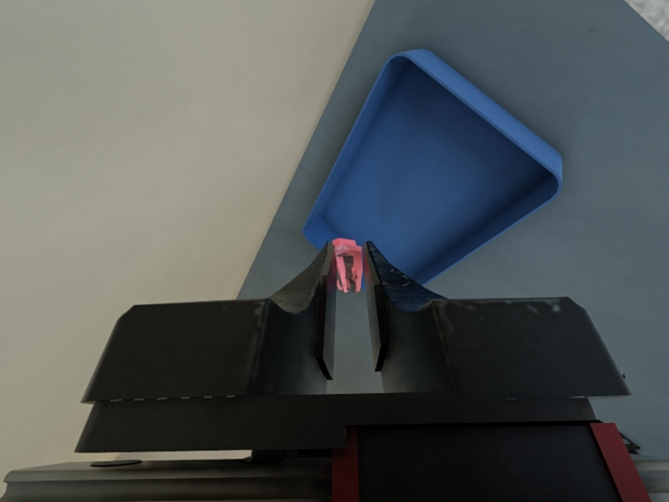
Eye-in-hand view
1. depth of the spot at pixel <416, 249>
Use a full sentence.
From the look of it, the spot at pixel <416, 249> is 27.5 cm from the camera.
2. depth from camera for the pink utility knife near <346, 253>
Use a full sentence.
The camera sees the pink utility knife near <346, 253> at a depth of 14.4 cm.
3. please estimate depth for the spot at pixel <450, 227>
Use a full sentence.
The estimated depth of the spot at pixel <450, 227> from the camera is 24.0 cm.
